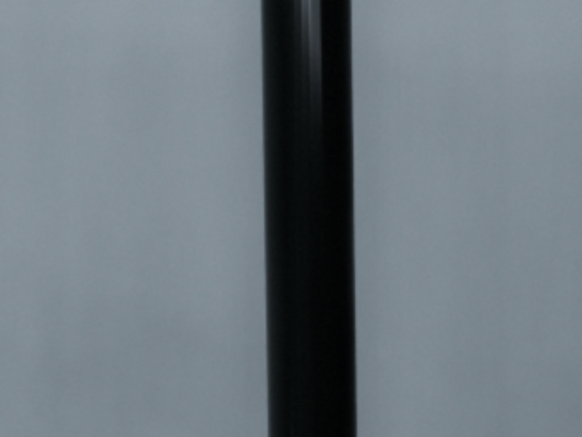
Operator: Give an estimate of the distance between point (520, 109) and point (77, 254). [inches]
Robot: 1.8
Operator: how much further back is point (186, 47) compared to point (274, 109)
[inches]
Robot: 1.8
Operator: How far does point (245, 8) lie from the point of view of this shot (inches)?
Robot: 5.1
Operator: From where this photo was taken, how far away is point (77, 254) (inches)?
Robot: 5.2
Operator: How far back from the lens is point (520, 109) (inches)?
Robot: 5.1
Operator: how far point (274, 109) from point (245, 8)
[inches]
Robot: 1.8
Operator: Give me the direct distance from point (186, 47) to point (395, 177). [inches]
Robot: 0.9
